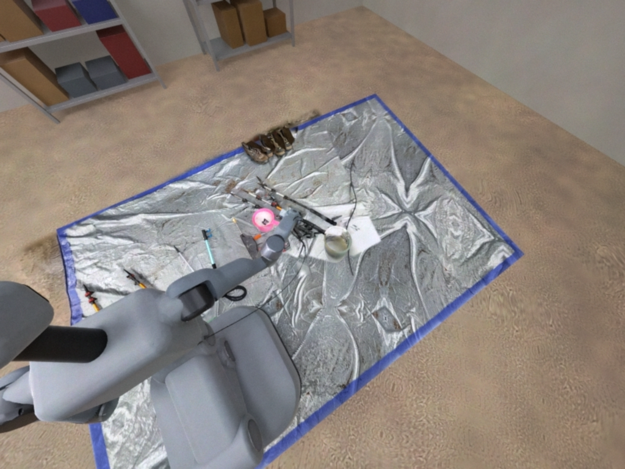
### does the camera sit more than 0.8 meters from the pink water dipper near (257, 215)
Yes.

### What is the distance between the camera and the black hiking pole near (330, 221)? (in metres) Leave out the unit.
1.49

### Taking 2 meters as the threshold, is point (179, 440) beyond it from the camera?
No.

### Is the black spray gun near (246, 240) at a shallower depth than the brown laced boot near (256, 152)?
Yes.

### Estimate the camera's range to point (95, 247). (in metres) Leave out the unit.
1.40

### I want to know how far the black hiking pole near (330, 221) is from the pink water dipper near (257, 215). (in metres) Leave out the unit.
0.53

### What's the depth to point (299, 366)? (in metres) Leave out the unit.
1.14

